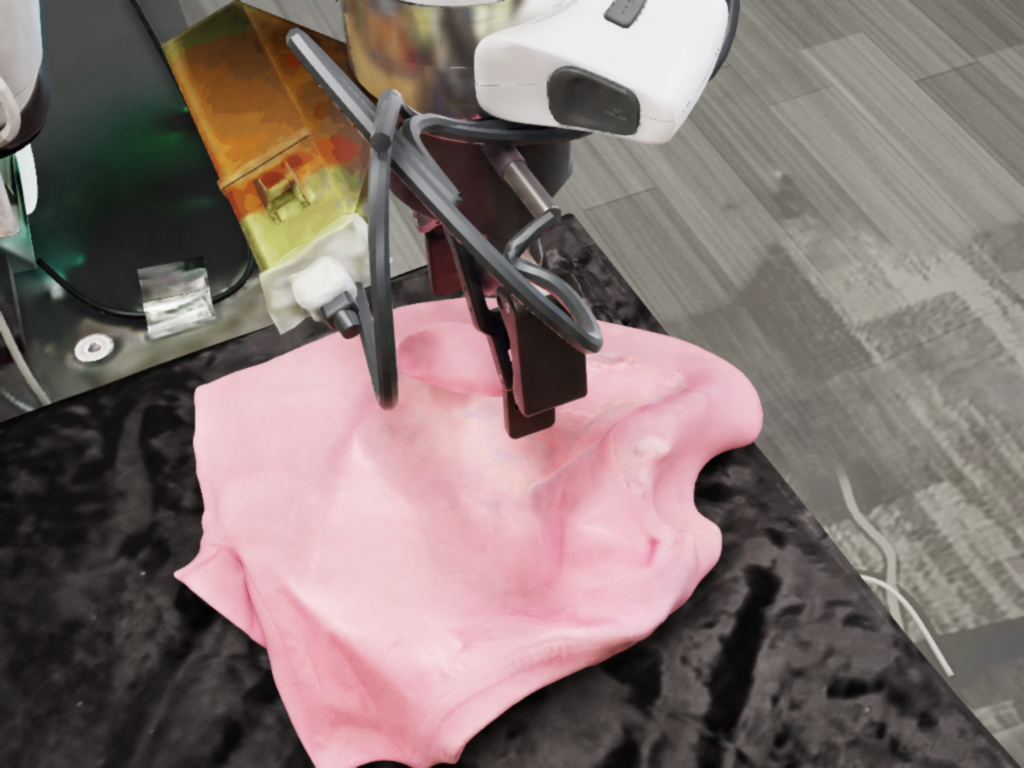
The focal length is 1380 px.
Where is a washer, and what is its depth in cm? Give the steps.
Position in the image: (86, 357)
Edge pixels: (75, 348), (113, 348)
Apparent size = 113 − 75 = 38 px
Real size ≈ 2.2 cm
Depth = focal length × real size ÷ apparent size = 1380 × 2.2 ÷ 38 = 79.9 cm
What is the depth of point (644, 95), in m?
0.439
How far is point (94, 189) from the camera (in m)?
0.880
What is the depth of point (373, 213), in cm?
34.3
